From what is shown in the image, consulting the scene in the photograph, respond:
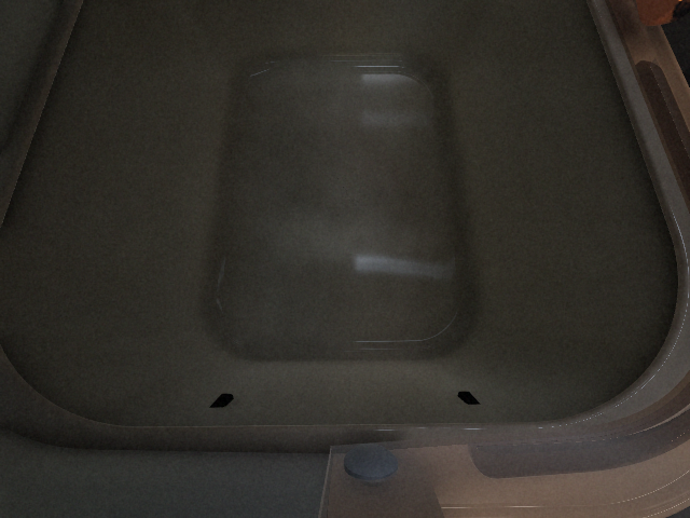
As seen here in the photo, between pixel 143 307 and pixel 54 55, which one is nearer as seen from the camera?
pixel 54 55

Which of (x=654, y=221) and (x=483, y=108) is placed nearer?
(x=654, y=221)

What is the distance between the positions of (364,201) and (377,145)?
0.063m

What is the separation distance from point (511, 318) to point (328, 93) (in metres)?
0.268

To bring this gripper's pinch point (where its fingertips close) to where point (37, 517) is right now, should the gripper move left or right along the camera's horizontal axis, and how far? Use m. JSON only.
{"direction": "left", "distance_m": 0.050}

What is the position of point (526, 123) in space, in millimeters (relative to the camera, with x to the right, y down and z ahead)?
(111, -83, 147)

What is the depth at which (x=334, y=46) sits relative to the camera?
254 millimetres

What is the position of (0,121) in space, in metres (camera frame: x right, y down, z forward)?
(-0.119, -0.047, 0.083)

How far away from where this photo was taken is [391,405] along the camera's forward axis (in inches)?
3.91

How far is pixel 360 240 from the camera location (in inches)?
8.44

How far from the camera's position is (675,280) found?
82 millimetres

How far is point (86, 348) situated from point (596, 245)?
8.87 inches

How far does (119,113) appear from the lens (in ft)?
0.417

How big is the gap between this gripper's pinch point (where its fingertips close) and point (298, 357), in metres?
0.082

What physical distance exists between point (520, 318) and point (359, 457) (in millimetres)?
140

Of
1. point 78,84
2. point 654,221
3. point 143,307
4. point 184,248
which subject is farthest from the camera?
point 184,248

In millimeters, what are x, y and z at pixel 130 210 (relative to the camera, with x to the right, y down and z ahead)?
(-118, -26, 133)

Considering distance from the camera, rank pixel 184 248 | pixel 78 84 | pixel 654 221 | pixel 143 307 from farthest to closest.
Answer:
pixel 184 248 → pixel 143 307 → pixel 78 84 → pixel 654 221

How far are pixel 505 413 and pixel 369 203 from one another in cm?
17.6

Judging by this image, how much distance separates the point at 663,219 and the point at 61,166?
0.236 metres

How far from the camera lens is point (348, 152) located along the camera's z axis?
23.7 centimetres

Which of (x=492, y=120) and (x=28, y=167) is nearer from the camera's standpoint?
(x=28, y=167)

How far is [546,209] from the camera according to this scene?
13.3 cm

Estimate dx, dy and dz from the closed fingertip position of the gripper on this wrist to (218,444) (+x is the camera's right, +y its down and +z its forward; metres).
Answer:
(-0.033, -0.023, -0.049)

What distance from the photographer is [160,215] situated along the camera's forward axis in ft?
0.501

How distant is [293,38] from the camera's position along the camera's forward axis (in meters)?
0.246

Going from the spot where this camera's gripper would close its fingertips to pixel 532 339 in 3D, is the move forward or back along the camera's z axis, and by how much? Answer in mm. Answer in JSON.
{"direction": "forward", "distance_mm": 18}
